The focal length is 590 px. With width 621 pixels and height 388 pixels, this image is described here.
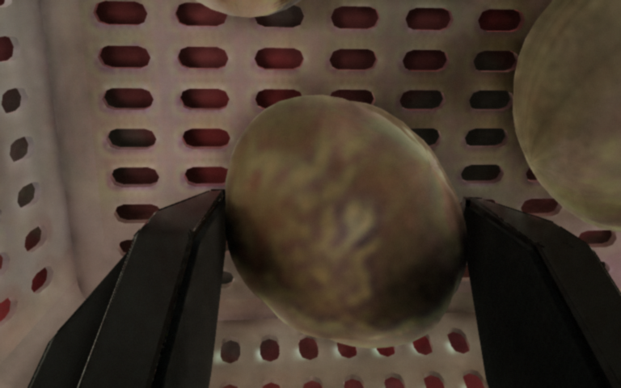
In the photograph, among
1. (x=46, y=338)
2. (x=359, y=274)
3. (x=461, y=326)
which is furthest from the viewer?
(x=461, y=326)

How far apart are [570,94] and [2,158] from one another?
10.2cm

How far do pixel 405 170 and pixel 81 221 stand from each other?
7.9 centimetres

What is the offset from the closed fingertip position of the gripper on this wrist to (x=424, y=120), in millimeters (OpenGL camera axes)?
(19, 18, -25)

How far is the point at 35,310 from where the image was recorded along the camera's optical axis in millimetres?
122

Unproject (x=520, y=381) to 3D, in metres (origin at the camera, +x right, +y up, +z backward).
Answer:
(0.028, -0.025, -0.080)

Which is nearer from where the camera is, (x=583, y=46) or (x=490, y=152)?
(x=583, y=46)

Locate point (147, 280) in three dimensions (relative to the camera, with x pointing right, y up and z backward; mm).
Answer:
(-19, -10, -68)

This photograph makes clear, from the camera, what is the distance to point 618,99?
9.2cm

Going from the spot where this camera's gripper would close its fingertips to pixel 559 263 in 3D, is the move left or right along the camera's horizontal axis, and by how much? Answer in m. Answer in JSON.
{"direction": "right", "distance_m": 0.025}

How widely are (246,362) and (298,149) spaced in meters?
0.065

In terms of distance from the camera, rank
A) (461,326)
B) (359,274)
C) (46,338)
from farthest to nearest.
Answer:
(461,326)
(46,338)
(359,274)

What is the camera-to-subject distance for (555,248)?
0.252 ft

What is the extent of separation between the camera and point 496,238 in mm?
89

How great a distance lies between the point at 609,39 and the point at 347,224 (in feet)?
0.169

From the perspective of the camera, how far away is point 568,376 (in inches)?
2.61

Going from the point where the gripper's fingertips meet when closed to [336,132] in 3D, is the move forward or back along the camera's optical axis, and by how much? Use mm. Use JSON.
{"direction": "back", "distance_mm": 17}

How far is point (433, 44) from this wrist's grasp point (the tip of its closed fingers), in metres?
0.044

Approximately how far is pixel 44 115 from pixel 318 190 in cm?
6.6

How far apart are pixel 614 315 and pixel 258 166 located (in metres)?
0.053

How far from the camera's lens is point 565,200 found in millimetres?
112

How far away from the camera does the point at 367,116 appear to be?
93 mm

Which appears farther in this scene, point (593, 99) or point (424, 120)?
point (424, 120)

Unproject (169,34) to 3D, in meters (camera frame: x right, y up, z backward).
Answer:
(-0.029, 0.033, -0.121)

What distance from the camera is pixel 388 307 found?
93 millimetres

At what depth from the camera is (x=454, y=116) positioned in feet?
0.438

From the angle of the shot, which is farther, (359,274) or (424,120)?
(424,120)
